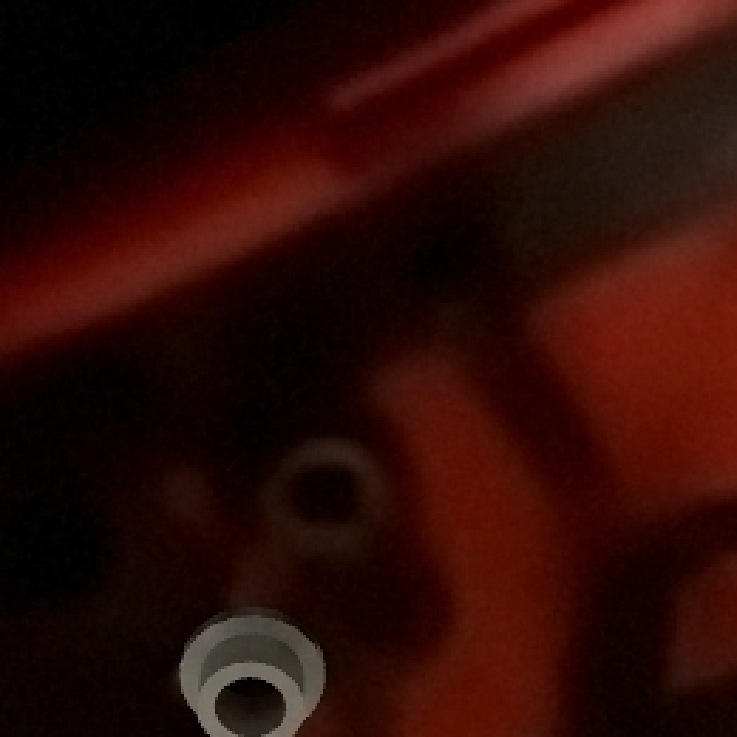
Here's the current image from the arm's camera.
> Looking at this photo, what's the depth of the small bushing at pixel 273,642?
14.6 cm
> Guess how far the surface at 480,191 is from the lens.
13.3 cm
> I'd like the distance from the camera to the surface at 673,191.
13.4 cm
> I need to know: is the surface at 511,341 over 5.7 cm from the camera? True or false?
true
